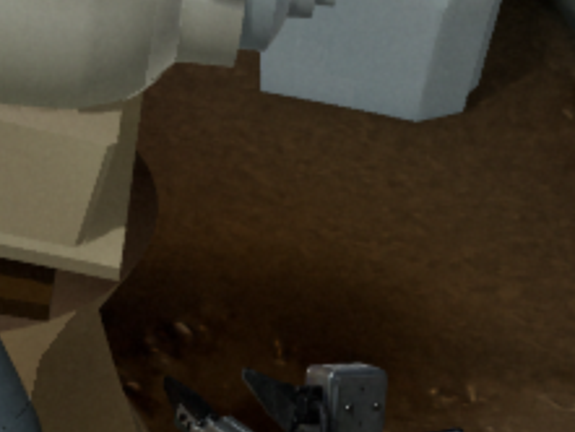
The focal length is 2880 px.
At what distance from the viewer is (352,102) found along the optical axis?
230.1cm

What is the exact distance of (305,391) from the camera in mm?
1635

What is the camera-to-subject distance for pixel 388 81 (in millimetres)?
2281

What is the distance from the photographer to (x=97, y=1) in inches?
61.84

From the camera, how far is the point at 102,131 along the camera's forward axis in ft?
5.289

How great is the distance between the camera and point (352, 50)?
2.266 m

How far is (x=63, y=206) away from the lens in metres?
1.625
